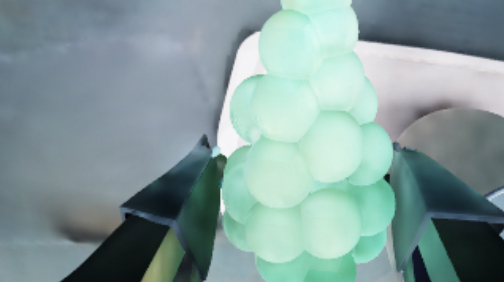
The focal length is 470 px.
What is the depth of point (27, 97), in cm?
26.1
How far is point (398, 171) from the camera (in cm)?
10.0
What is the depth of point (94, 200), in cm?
30.4
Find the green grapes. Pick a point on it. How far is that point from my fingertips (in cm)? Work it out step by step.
Where the fingertips would meet: at (307, 165), depth ≈ 11.1 cm
Green grapes: at (274, 201), depth ≈ 8.7 cm
Forward = object depth - fingertip depth = 8.7 - 11.1 = -2.4 cm
Right of the fingertips ≈ -0.6 cm
Down from the fingertips ≈ 0.3 cm
Total distance = √(forward² + right² + down²) = √((-2.4)² + (-0.6)² + 0.3²) = 2.5 cm
